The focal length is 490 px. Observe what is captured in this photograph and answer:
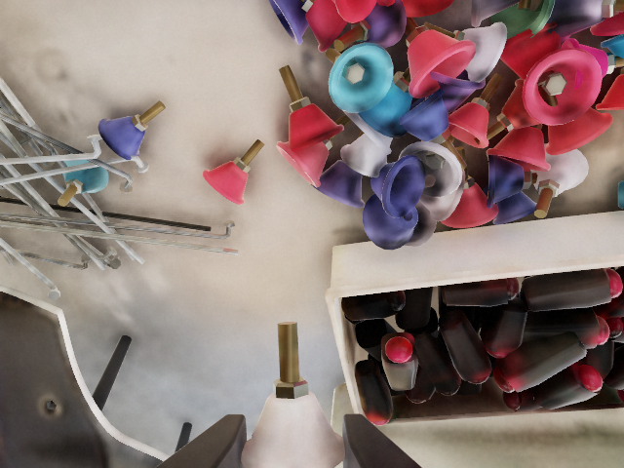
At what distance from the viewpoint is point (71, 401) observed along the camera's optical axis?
0.22 metres

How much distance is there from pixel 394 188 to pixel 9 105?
0.17m

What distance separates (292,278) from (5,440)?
15.5cm

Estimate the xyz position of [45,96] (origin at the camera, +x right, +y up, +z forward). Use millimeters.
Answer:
(-115, 59, 209)

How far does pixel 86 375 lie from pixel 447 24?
30.0 centimetres

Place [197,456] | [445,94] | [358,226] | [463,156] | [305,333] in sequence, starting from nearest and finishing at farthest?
1. [197,456]
2. [445,94]
3. [463,156]
4. [358,226]
5. [305,333]

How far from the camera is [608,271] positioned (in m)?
0.20

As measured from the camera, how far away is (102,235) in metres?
0.22

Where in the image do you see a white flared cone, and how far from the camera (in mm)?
[308,438], 93 mm

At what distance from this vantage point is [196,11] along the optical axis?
186mm

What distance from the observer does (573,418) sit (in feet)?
0.86

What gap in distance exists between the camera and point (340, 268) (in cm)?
23.0

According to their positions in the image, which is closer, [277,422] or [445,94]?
[277,422]

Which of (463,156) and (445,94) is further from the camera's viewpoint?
(463,156)

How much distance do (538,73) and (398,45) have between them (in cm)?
5.3

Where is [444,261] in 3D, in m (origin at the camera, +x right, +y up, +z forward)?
(0.060, -0.013, 0.220)

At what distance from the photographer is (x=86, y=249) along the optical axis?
0.24 metres

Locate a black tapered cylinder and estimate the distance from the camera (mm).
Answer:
(543, 360), 211 mm

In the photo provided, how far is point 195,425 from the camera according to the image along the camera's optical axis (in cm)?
35.7
